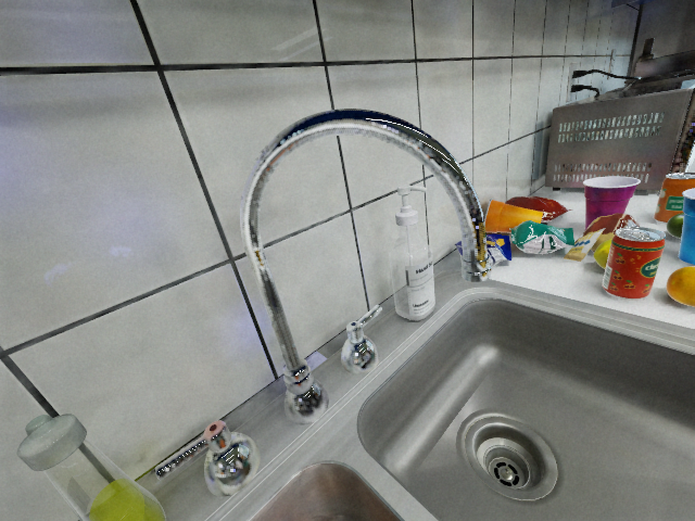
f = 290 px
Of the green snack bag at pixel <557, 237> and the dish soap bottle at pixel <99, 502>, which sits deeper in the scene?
green snack bag
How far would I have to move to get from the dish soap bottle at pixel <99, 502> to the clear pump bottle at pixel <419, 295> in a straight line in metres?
0.418
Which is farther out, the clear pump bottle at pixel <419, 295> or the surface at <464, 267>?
clear pump bottle at pixel <419, 295>
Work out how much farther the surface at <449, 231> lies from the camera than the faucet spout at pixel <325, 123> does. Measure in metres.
0.477
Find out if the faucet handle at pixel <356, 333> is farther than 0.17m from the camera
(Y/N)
Y
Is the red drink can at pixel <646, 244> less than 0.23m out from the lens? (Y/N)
N
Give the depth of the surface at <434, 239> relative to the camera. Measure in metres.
0.652
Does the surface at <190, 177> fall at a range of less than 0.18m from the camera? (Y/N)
N
